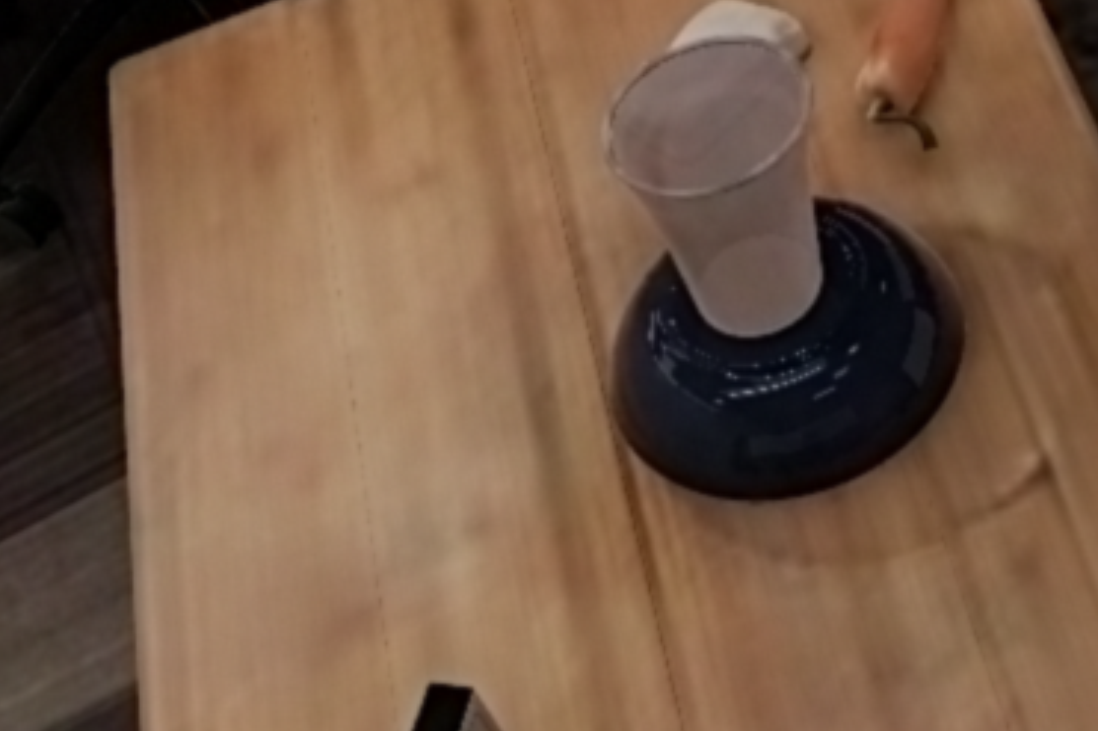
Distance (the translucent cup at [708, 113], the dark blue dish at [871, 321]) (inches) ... 5.4
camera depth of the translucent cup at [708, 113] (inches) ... 41.2
